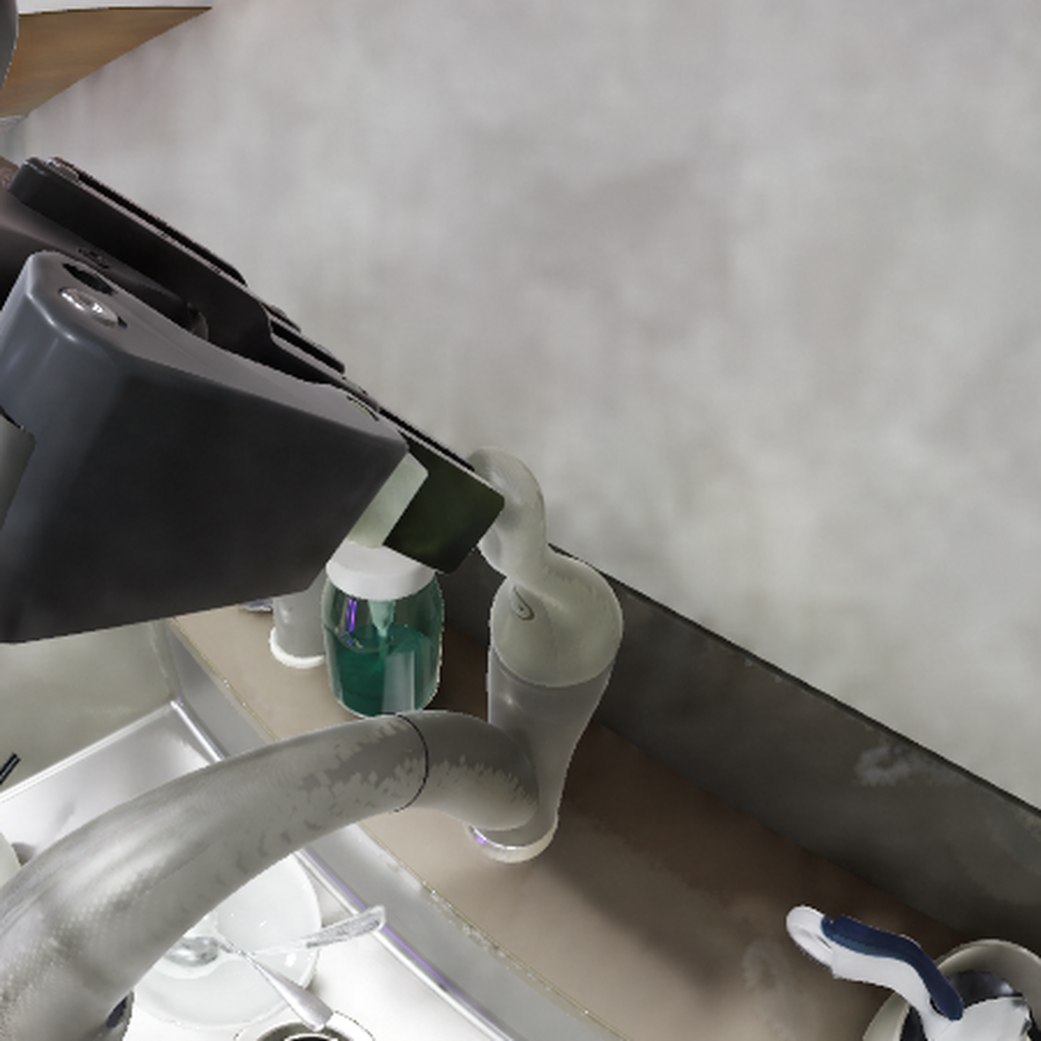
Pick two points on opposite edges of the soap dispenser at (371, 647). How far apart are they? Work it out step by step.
Real size ≈ 6.4 cm
Endpoints: (326, 649), (441, 646)
Size in the image = sqrt((441 - 326)^2 + (649 - 646)^2) = 115 px
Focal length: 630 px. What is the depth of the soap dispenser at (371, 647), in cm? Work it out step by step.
Distance from the camera = focal length * real size / size in the image = 630 * 6.4 / 115 = 35.1 cm
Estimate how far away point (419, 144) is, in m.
0.310
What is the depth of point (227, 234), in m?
0.483
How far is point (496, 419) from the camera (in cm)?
34.7
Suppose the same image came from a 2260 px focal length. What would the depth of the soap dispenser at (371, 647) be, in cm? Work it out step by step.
Distance from the camera = focal length * real size / size in the image = 2260 * 6.4 / 115 = 125.8 cm
